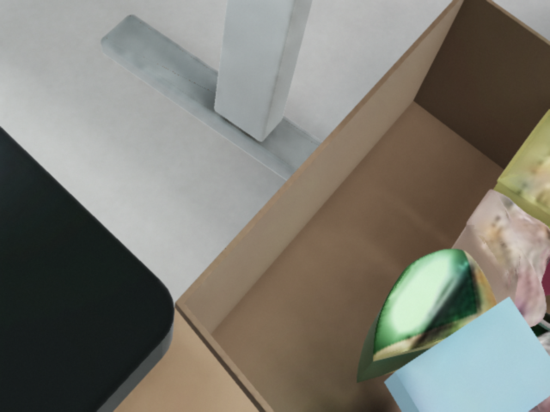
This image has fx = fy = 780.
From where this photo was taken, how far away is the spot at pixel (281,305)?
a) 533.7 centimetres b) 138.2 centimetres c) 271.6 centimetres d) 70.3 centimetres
d)

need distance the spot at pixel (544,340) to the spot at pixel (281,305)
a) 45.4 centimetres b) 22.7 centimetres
b)

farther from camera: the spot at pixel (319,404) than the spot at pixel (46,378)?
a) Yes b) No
a)

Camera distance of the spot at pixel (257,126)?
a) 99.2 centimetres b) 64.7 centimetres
a)

